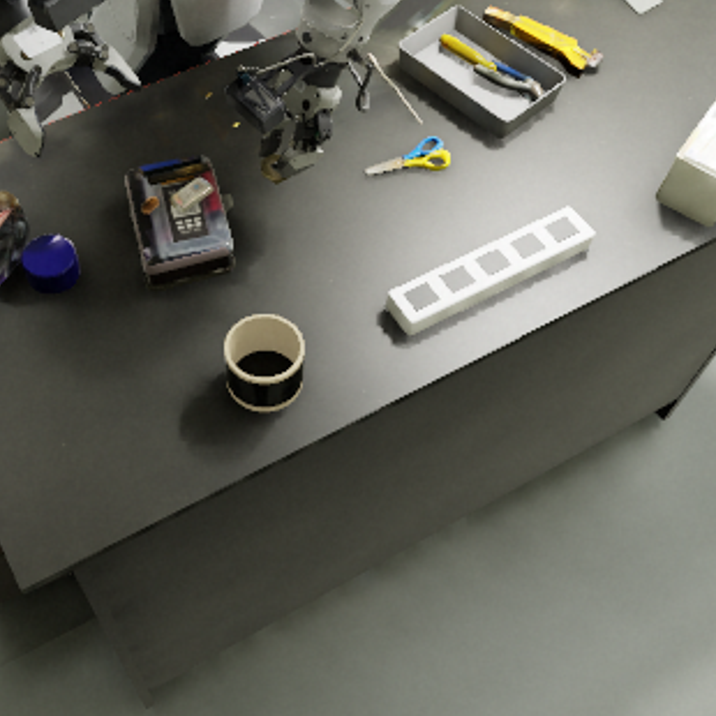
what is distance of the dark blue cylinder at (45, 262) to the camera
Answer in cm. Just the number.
118.2

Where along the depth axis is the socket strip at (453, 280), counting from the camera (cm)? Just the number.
117.0

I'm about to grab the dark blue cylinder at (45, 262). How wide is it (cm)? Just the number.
7.2

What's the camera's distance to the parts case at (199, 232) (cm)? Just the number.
118.6

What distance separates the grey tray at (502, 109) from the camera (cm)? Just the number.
135.4

